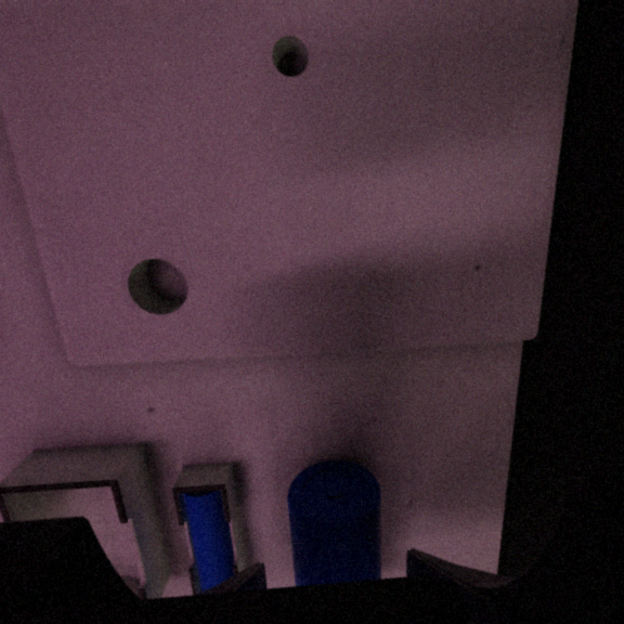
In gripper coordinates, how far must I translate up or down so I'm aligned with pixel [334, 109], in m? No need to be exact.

0.14 up

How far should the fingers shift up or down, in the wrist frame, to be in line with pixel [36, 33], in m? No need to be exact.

0.16 up

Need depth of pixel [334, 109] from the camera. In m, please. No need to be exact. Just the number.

0.11

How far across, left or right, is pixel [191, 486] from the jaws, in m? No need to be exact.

0.05 to the left

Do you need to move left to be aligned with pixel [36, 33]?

Yes

